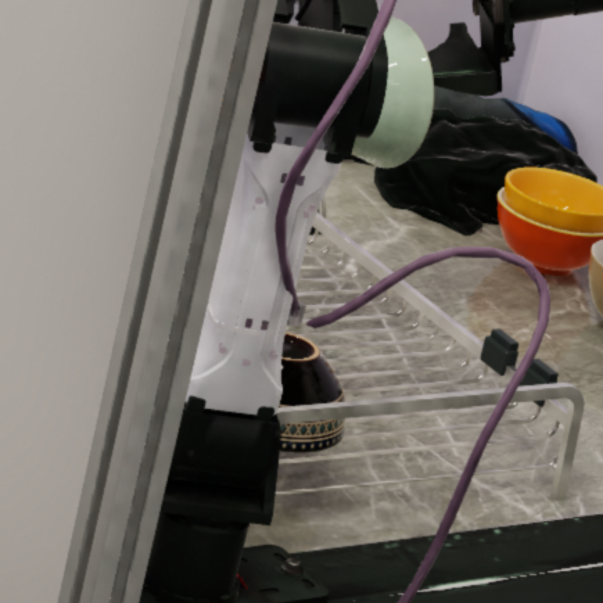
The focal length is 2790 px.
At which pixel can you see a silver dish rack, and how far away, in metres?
(498, 359), 2.210 metres

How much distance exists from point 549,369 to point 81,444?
2.689 ft

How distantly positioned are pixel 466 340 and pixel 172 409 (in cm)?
90.5

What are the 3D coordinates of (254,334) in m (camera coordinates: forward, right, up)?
(1.785, -0.030, -0.021)

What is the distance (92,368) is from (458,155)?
4.469 ft

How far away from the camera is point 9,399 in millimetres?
1467

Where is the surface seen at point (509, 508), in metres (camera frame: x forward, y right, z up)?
(2.141, 0.158, -0.157)

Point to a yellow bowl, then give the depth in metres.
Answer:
(528,185), 2.646 metres

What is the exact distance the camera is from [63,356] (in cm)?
142.1

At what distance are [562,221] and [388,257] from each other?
0.161 meters

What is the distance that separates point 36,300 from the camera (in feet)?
4.723

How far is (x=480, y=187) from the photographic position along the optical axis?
271.0 centimetres

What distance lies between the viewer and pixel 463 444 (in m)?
2.117

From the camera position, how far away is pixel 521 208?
101.27 inches

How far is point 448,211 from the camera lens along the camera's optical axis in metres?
2.679

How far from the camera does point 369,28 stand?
1737 millimetres
